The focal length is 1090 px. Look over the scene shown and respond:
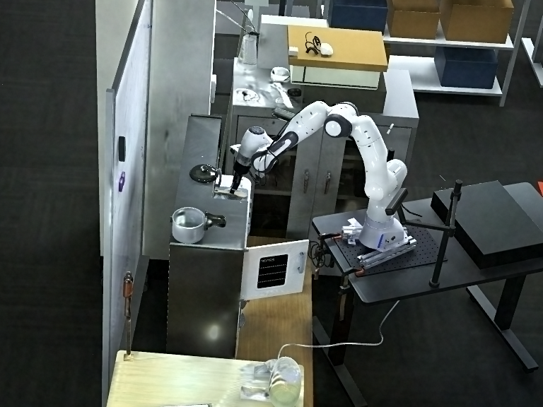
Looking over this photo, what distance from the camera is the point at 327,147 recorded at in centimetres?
545.5

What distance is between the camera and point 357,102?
17.433 feet

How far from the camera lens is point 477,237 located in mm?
4979

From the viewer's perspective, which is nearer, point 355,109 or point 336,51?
point 355,109

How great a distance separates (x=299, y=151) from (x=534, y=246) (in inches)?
49.14

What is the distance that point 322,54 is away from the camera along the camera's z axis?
5210 millimetres

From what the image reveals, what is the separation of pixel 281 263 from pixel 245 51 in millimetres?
1556

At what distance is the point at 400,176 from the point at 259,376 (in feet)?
3.47

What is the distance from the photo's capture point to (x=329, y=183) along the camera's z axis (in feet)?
18.23

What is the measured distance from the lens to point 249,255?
13.966ft

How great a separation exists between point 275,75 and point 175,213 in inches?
57.28

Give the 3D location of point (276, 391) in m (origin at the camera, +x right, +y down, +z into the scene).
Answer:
(0.021, 0.737, 4.284)

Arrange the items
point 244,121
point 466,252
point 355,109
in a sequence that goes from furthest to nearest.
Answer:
point 244,121 → point 466,252 → point 355,109

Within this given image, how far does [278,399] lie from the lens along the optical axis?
13.983ft

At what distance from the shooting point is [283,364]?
4.39m

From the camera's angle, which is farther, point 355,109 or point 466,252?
point 466,252

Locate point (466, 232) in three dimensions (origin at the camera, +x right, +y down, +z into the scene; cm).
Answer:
(89.4, 13.1, 500.4)

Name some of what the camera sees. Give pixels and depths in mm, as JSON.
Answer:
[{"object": "white door", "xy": [270, 270], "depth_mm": 4341}, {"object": "grey pot", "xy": [184, 225], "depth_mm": 4291}]
